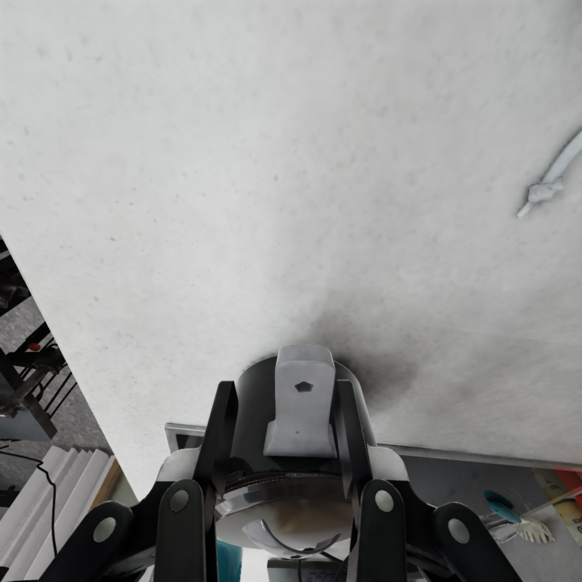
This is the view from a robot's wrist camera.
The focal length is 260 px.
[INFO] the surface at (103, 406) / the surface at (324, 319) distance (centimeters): 22.5
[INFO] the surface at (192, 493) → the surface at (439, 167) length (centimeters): 15.9
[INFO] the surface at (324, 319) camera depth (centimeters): 17.5
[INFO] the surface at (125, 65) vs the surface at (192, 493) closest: surface at (192, 493)
